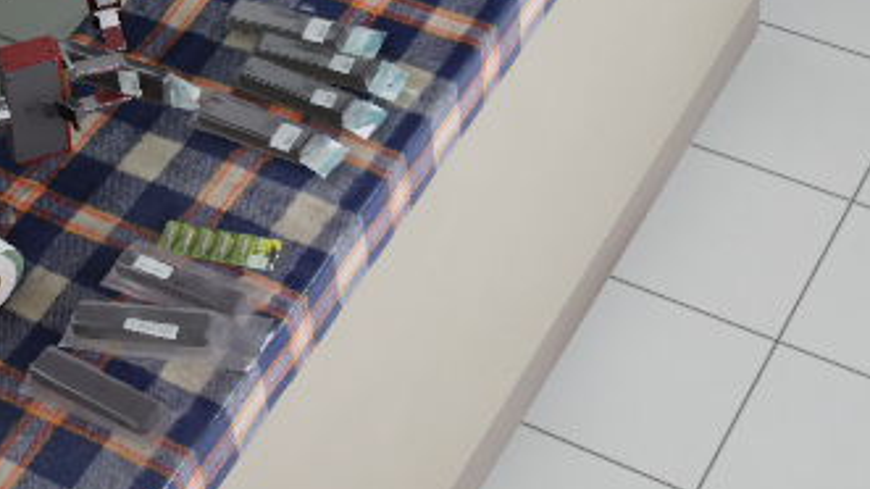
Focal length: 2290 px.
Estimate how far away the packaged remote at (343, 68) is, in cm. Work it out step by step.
Actual size ≈ 21.2 cm
Edges: (254, 44), (404, 85)
Size in the image = √((404 − 254)² + (85 − 44)²) = 156 px
Depth = focal length × actual size / size in the image = 2290 × 21.2 / 156 = 311.2 cm
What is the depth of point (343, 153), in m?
2.90
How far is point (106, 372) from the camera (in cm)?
272.6
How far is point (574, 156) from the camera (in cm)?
360.9
